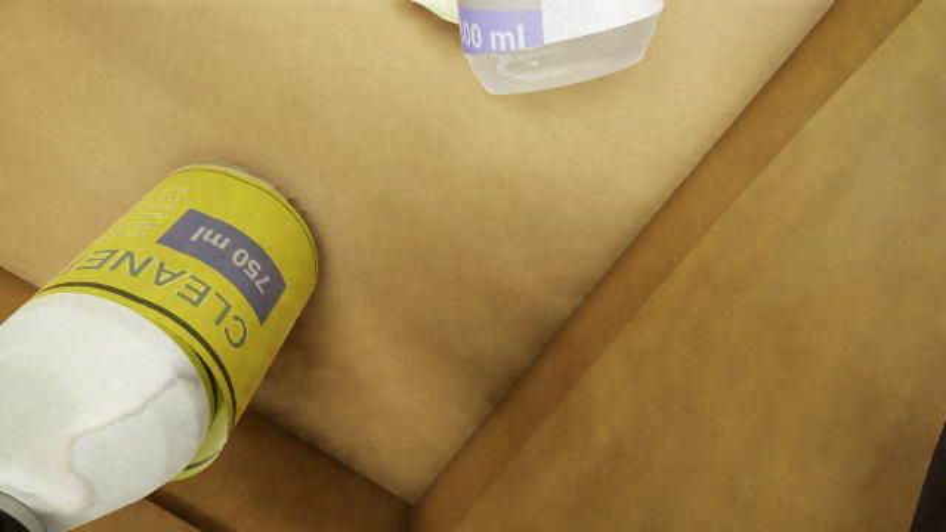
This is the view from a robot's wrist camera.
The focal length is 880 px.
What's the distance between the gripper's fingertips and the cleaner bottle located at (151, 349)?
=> Around 8.5 inches
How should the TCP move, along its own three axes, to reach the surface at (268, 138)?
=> 3.4 inches to the left, 3.8 inches down and 11.3 inches forward
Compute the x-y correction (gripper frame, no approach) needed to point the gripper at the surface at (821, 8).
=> 5.1 inches to the right and 1.4 inches down
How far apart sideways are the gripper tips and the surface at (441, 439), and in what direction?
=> 0.6 inches to the left
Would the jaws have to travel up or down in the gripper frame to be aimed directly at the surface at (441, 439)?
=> Down
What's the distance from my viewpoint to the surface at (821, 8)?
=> Around 12.7 inches
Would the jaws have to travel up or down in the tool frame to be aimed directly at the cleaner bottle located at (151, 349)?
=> Down
